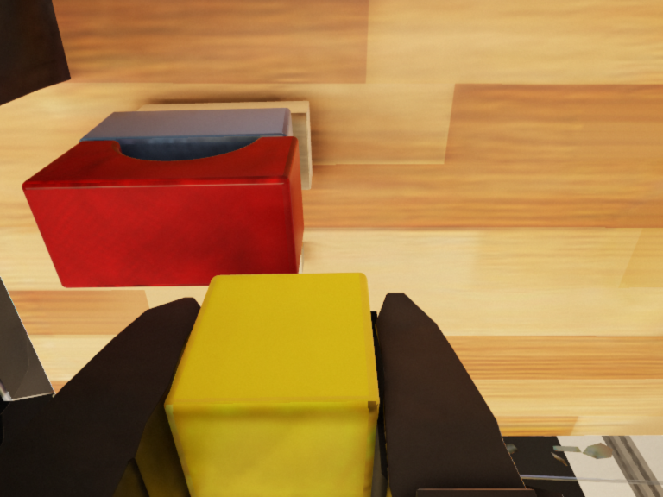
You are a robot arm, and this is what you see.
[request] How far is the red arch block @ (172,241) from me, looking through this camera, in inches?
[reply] 4.4 inches
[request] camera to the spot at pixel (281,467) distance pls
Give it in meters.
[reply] 0.067 meters
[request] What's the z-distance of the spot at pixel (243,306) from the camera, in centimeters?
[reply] 7.7 centimeters
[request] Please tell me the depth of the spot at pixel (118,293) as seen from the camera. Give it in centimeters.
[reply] 21.4 centimeters
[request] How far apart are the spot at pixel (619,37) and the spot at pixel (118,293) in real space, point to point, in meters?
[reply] 0.224 meters
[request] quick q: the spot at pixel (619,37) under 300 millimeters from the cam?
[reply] yes
